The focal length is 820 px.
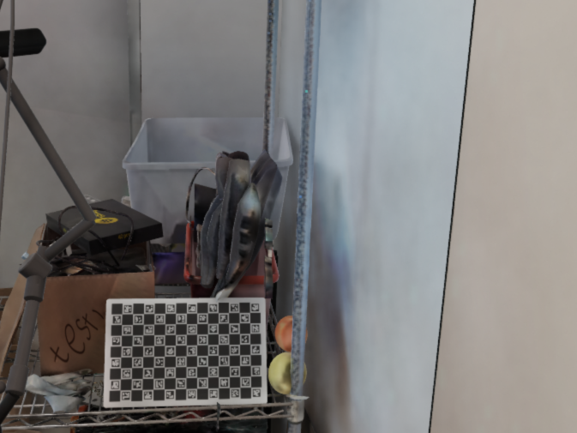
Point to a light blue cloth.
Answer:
(69, 393)

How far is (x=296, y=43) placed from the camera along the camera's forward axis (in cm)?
216.2

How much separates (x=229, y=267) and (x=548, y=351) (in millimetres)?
845

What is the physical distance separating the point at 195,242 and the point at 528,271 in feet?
3.670

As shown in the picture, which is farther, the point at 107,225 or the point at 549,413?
the point at 107,225

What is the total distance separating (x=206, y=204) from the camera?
183.1cm

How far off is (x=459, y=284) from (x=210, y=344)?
68.7cm

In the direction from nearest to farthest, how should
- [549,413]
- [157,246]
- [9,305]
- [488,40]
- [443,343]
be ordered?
[549,413]
[488,40]
[443,343]
[9,305]
[157,246]

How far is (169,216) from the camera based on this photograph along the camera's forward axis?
2030 mm

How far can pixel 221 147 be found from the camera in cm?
237.3

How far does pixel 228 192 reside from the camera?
154.1cm

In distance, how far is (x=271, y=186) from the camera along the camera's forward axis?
1.577 m

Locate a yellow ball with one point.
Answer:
[284,362]

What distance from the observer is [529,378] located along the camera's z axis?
0.792 m

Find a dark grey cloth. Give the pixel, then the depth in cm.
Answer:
[222,240], 153.3 cm

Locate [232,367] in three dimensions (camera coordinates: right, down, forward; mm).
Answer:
(-105, 283, 1542)

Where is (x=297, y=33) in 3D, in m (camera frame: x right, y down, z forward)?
(0.022, -0.479, 2.147)

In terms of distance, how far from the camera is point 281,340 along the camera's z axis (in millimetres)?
1574

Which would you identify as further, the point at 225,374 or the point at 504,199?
the point at 225,374

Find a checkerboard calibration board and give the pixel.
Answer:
(231,337)

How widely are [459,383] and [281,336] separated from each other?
2.086 feet
